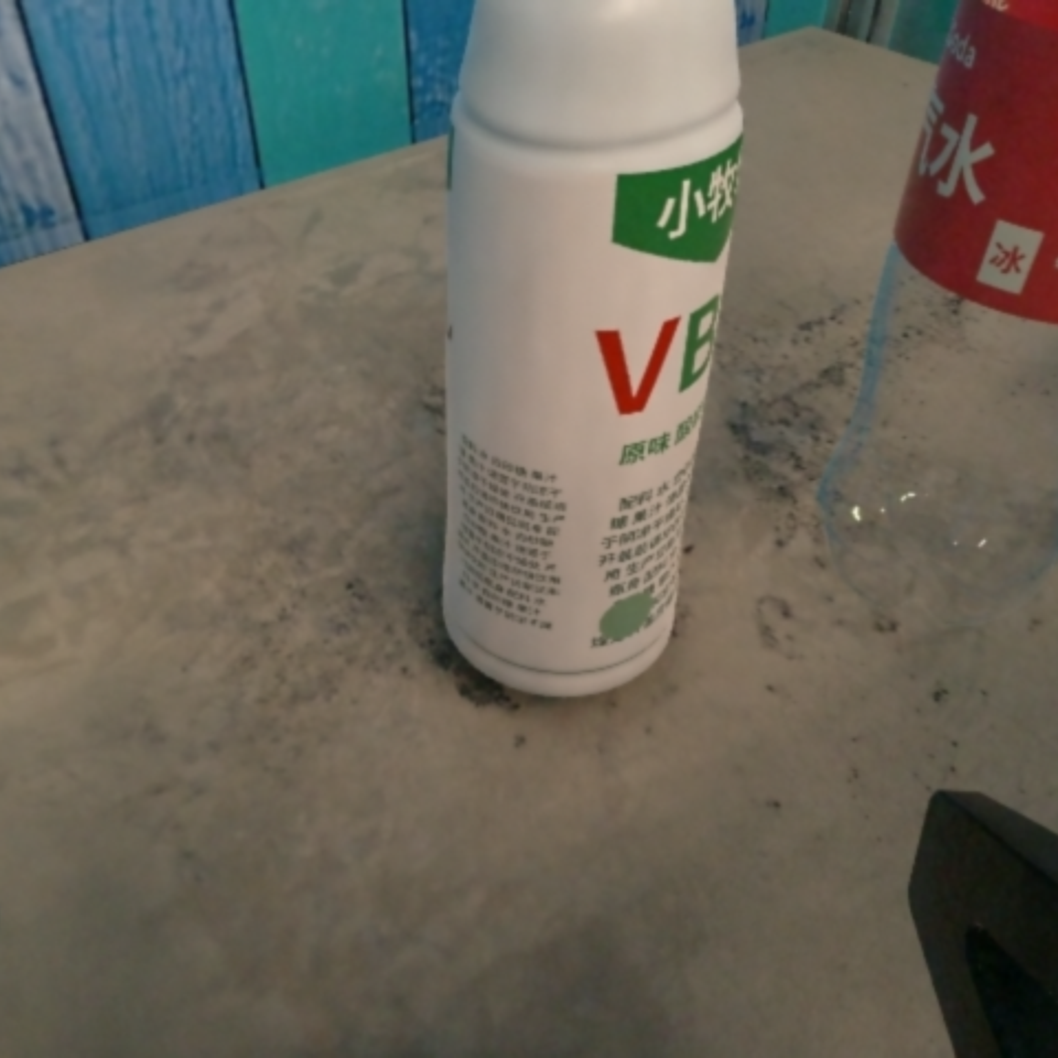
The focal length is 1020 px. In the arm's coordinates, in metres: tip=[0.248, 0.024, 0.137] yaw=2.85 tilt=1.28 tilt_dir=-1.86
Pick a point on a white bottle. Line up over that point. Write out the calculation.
White bottle: pixel (563, 210)
Spot straight below the gripper: below the image
Gap right in the image: about 0.019 m
Gap up in the image: about 0.120 m
Image right, in the arm's axes = (cos(yaw), sin(yaw)) = (cos(2.85), sin(2.85)) = (-0.958, 0.287)
Image up, in the arm's axes = (-sin(yaw), cos(yaw)) = (-0.287, -0.958)
Move = gap right * image right + gap up * image up = 0.019 * (-0.958, 0.287) + 0.120 * (-0.287, -0.958) = (-0.053, -0.110) m
Target = tip + move = (0.248, 0.024) + (-0.053, -0.110) = (0.195, -0.086) m
Length of the move = sqrt((-0.053)^2 + (-0.110)^2) = 0.122 m
Lined up before moving (within 0.02 m)? 0.122 >= 0.02, so no
